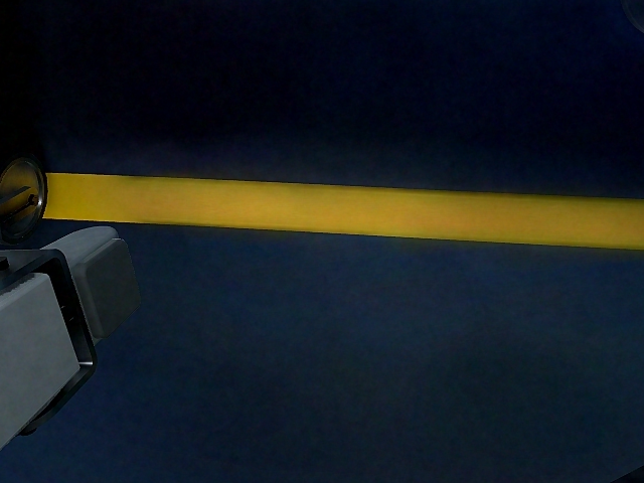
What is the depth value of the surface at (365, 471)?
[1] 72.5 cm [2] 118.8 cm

[2] 118.8 cm

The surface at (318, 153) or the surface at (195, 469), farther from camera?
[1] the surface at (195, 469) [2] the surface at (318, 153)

[1] the surface at (195, 469)

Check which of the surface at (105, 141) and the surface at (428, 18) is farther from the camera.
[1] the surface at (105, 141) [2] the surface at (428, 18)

[1] the surface at (105, 141)

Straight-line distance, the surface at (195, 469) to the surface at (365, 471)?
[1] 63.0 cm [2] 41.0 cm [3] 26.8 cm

[2] 41.0 cm

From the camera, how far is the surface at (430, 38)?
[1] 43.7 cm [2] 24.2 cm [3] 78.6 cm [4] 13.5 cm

[3] 78.6 cm

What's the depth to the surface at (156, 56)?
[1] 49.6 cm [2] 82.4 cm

[2] 82.4 cm

